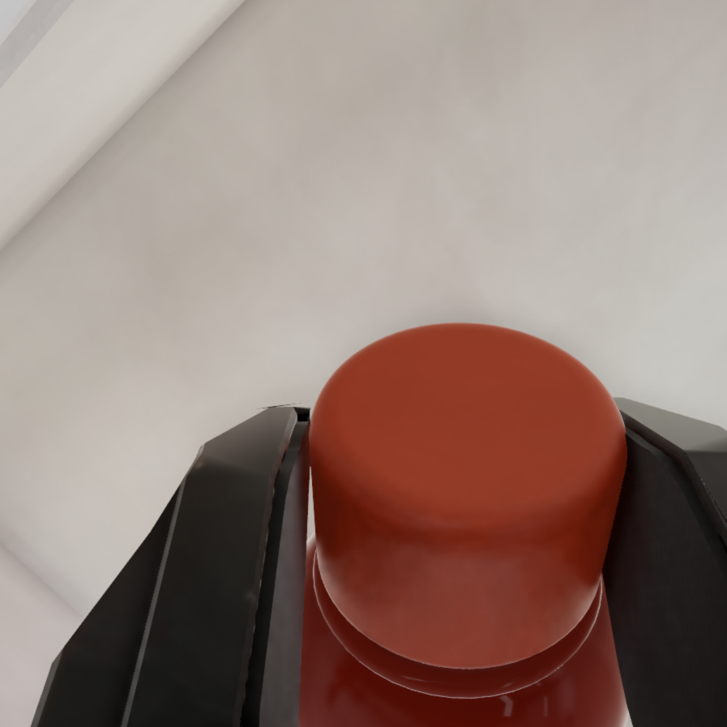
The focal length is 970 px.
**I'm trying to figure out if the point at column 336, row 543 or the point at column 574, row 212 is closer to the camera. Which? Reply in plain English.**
In the comparison between the point at column 336, row 543 and the point at column 574, row 212, the closer to the camera is the point at column 336, row 543.

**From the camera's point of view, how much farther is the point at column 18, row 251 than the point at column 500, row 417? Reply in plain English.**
Depth-wise, the point at column 18, row 251 exceeds the point at column 500, row 417 by 54 mm.

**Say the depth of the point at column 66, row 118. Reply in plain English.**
The scene depth at the point at column 66, row 118 is 95 mm.

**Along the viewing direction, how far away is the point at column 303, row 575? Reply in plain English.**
The z-distance from the camera to the point at column 303, row 575 is 98 mm.

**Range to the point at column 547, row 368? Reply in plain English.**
From where the picture was taken, the point at column 547, row 368 is about 96 mm away.

